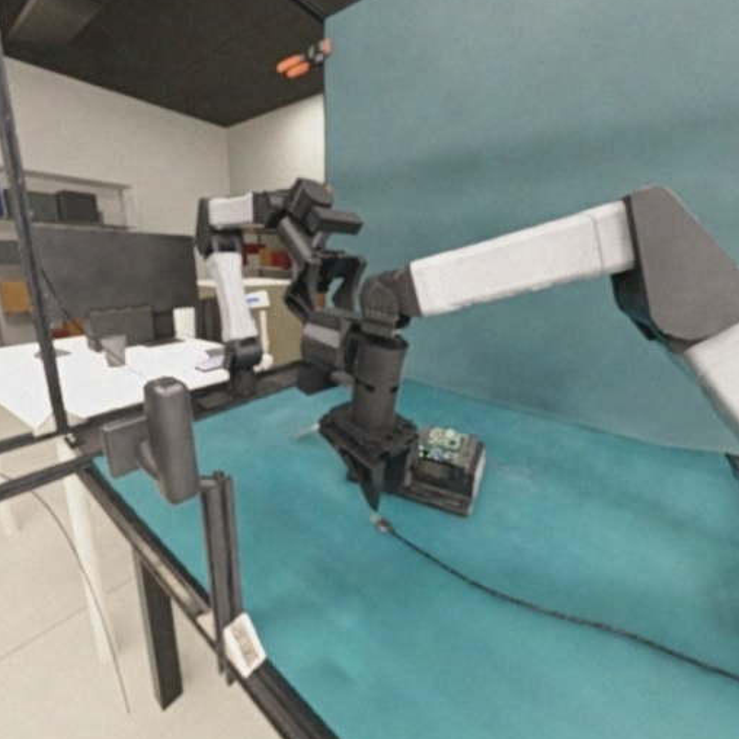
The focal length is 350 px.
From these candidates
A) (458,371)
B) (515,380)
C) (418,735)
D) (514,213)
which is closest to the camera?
(418,735)

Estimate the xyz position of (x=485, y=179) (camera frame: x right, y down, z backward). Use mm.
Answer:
(269, -451, -773)

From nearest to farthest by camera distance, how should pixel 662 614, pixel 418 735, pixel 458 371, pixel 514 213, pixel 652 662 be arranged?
pixel 418 735, pixel 652 662, pixel 662 614, pixel 514 213, pixel 458 371

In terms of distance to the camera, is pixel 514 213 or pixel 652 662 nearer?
pixel 652 662

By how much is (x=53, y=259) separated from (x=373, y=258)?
1052 mm

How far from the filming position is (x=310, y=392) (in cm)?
45.5

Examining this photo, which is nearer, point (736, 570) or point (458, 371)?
point (736, 570)

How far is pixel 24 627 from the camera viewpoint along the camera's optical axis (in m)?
1.105

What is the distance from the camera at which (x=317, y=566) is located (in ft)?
1.370

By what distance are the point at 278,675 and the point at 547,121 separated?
0.954m

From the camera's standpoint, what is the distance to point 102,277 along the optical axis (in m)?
1.233

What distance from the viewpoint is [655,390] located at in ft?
2.267

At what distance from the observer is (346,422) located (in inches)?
16.79

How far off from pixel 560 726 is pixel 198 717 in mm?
1001

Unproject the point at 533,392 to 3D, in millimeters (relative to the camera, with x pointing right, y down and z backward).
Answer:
(382, 40, -824)

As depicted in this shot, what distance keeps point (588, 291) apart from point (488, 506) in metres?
0.499

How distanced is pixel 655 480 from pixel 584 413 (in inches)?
8.00

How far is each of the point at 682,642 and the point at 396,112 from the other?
1.082m

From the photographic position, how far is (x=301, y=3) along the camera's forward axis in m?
0.846

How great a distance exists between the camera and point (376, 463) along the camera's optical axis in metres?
0.405

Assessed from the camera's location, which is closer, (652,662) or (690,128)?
(652,662)

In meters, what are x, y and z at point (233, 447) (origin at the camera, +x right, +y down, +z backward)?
(-0.246, 0.131, -0.653)

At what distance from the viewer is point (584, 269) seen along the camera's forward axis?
0.294 meters
